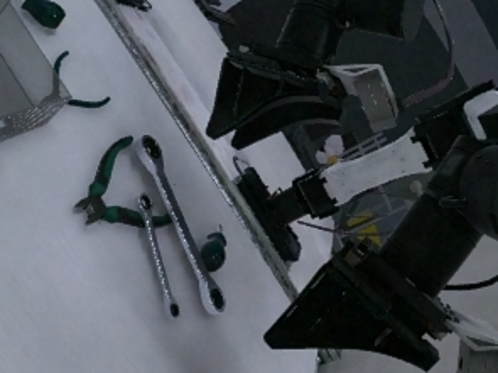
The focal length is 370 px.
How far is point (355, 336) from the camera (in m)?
0.232
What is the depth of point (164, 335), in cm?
37.1
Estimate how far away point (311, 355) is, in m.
0.641
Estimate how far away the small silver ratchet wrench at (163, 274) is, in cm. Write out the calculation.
True size ≈ 13.9 cm
Endpoints: (141, 194), (175, 318)
Size in the image = √((175 - 141)² + (318 - 194)²) = 129 px
Distance = focal length × true size / size in the image = 370 × 13.9 / 129 = 39.9 cm
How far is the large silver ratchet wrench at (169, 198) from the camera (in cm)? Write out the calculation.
True size ≈ 23.1 cm
Endpoints: (142, 136), (219, 312)
Size in the image = √((219 - 142)² + (312 - 136)²) = 192 px
Distance = focal length × true size / size in the image = 370 × 23.1 / 192 = 44.5 cm
